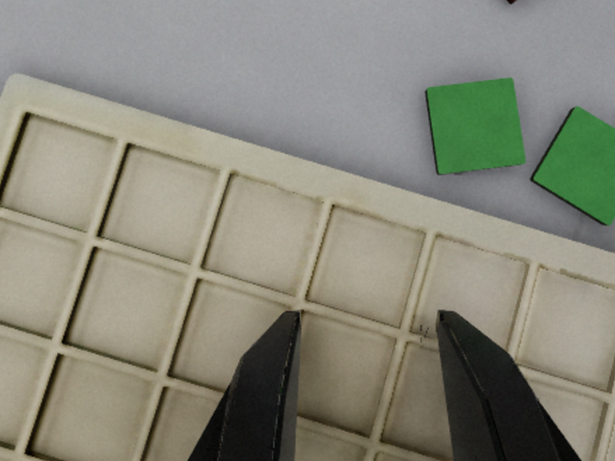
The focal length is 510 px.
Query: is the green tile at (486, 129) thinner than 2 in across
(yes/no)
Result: Yes
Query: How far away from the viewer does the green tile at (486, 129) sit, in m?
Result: About 0.141 m
